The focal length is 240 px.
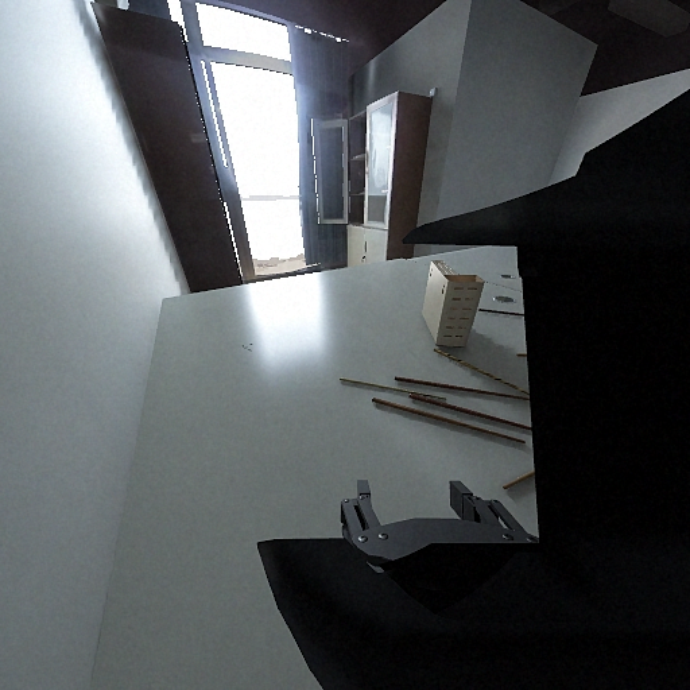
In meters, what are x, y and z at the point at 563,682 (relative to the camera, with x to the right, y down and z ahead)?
(0.011, 0.017, 0.012)

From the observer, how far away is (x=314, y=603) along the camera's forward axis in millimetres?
13

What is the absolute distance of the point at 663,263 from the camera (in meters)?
0.017

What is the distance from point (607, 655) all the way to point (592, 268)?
2.1cm

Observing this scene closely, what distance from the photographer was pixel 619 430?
1.3 cm

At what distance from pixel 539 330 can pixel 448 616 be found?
0.052ft

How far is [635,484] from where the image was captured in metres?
0.013

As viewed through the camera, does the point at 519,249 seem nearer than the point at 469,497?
Yes

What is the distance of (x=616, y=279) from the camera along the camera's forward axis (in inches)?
0.54

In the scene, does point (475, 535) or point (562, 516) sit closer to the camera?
point (562, 516)

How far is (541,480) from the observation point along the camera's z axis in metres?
0.014

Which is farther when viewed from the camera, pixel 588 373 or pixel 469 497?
pixel 469 497

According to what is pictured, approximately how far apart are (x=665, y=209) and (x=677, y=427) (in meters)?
0.012

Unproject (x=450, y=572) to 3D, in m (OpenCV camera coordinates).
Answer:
(0.006, 0.012, 0.013)

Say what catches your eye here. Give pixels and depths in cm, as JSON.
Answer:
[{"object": "cream utensil holder", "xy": [450, 298], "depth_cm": 53.5}]

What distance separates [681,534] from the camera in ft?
0.040

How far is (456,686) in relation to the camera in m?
0.012
